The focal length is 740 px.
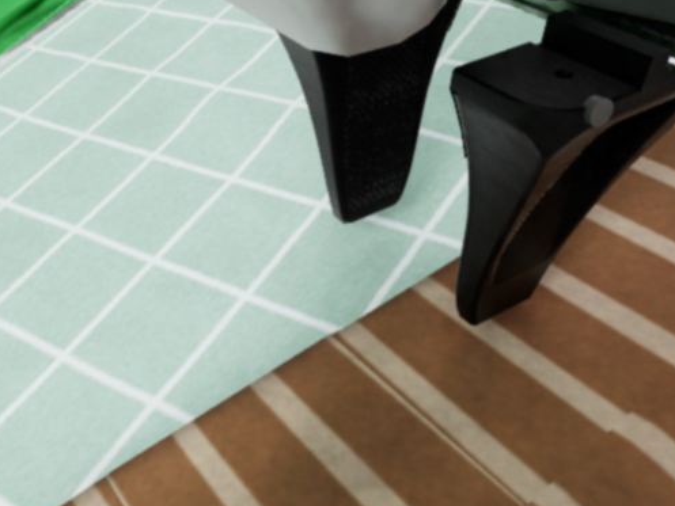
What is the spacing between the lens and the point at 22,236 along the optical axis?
0.861 feet

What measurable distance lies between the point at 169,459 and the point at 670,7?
0.467ft

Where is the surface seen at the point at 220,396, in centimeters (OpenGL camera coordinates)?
(-3.3, -4.1, -20.5)

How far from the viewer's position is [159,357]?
217 mm

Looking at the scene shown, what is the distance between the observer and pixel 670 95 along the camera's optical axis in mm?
150

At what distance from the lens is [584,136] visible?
0.141 meters

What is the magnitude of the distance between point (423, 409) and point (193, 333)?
0.248 feet

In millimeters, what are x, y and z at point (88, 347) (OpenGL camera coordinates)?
(-77, -30, -221)

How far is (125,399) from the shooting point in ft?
0.675

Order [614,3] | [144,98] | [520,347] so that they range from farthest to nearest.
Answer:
[144,98] > [520,347] > [614,3]

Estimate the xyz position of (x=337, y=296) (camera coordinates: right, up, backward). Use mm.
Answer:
(-1, -14, -229)

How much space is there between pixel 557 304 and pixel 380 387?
53 millimetres

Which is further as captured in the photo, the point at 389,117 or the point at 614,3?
the point at 389,117

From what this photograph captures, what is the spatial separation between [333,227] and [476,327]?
0.216 feet

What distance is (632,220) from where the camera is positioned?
228mm

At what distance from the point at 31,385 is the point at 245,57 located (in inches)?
7.25

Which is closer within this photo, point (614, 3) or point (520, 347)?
point (614, 3)

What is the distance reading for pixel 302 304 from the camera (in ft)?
0.748

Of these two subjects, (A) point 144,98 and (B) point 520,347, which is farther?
(A) point 144,98

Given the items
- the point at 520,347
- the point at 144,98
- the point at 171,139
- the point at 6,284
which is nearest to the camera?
the point at 520,347

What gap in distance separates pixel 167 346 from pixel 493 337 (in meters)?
0.094

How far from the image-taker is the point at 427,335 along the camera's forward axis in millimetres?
207

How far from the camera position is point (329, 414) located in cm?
19.0
